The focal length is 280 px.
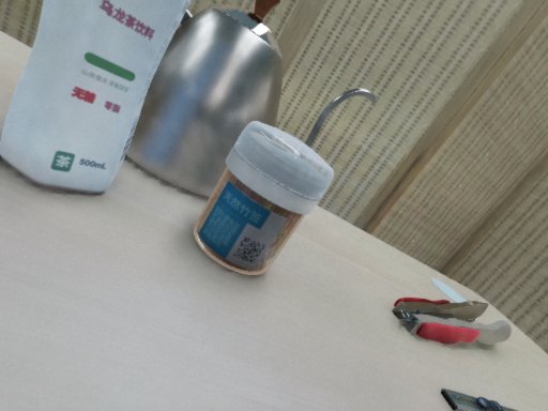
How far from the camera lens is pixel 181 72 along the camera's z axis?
228 mm

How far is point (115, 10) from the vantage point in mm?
132

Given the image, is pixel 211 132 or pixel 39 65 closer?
pixel 39 65

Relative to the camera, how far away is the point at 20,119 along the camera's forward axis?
5.82 inches

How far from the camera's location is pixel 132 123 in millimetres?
173

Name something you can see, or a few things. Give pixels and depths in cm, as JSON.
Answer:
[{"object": "clear jar", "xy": [249, 237], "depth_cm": 18.0}, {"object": "white bottle", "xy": [105, 95], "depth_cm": 15.1}, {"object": "silver kettle lid", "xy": [254, 20], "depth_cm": 24.6}]

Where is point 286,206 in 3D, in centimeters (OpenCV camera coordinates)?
(0.8, 0.0, 17.1)

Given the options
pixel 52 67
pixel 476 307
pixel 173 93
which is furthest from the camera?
pixel 476 307

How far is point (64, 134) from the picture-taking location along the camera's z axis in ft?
0.486

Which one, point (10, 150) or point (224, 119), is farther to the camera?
point (224, 119)

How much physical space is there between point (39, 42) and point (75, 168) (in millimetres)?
64

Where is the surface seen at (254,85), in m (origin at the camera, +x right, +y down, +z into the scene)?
(-0.017, -0.105, 0.245)

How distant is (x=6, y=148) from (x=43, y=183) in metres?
0.026

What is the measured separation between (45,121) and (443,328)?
0.352m

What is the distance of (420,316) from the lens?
266 millimetres

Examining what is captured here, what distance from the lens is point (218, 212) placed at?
183mm

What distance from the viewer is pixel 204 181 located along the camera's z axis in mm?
255

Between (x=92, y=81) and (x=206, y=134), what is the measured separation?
10.1cm
